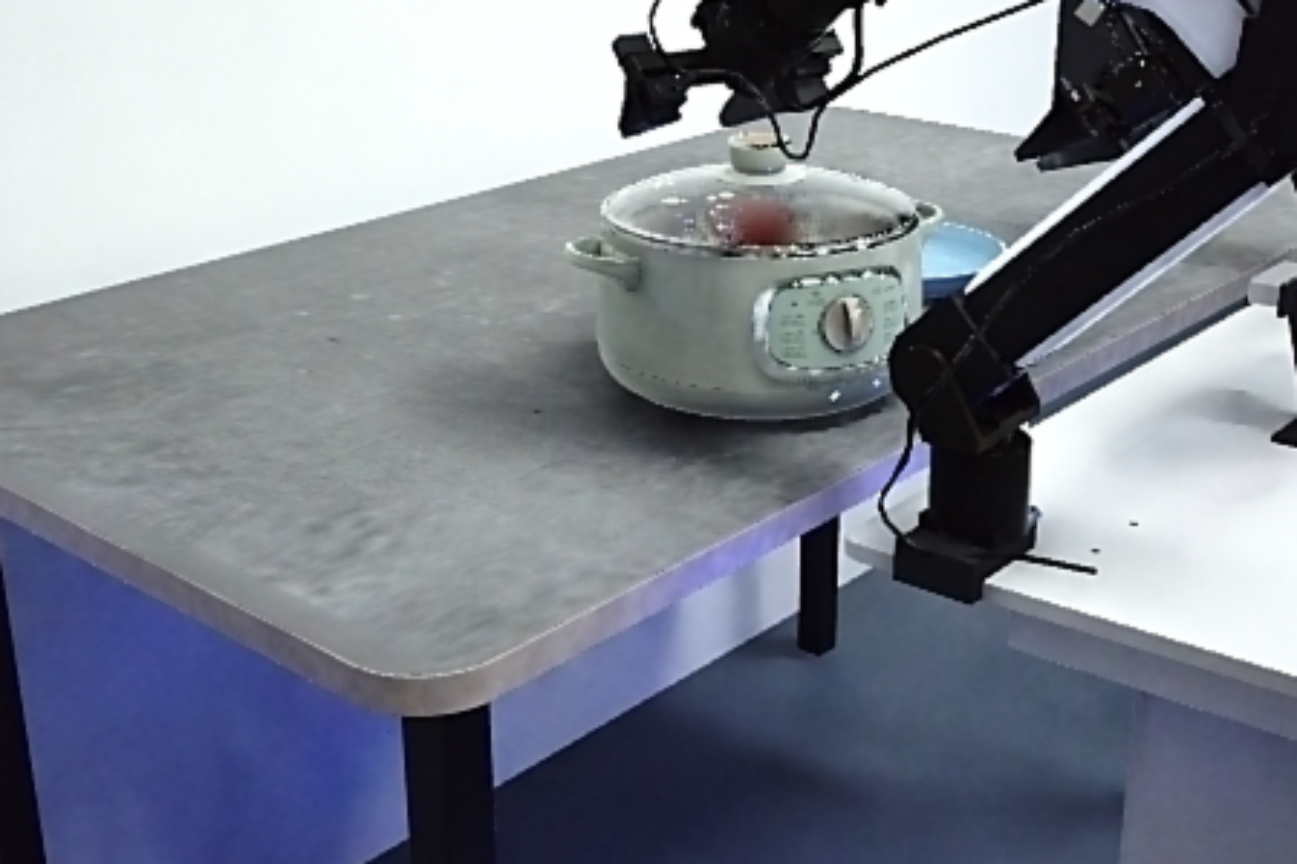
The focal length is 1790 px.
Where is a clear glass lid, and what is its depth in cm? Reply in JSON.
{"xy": [836, 212], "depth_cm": 127.7}
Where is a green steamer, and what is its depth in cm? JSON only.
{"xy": [778, 313], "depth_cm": 123.9}
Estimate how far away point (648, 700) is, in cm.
241.3
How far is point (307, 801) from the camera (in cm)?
198.0
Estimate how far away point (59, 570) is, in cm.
166.7
